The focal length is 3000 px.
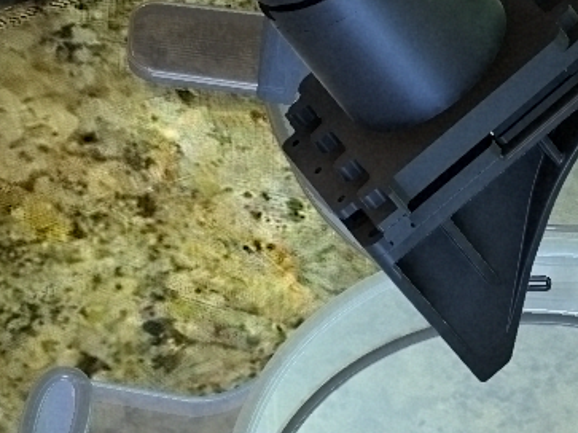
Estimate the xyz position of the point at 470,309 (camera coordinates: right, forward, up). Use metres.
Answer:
(0.057, 0.935, -0.029)

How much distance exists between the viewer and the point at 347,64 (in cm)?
87.1

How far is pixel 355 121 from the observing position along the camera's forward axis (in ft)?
2.950

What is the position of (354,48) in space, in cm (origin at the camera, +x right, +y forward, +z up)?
(1.9, 86.6, 4.8)

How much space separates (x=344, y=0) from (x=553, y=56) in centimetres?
6.6

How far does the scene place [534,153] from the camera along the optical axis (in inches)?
36.02

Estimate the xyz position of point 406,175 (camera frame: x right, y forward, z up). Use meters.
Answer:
(0.034, 0.876, 0.012)

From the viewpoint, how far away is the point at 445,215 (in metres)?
0.892

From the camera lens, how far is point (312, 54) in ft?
2.870

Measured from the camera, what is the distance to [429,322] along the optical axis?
36.35 inches

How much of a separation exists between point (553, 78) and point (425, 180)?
48 millimetres

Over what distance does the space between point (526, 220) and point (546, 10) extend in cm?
7.0

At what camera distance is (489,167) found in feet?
2.920

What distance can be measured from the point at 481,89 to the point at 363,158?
0.041 meters

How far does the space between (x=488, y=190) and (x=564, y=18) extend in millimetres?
64

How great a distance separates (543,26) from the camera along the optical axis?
0.880m

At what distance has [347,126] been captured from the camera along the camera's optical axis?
2.968ft

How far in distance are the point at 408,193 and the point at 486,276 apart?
0.061 metres
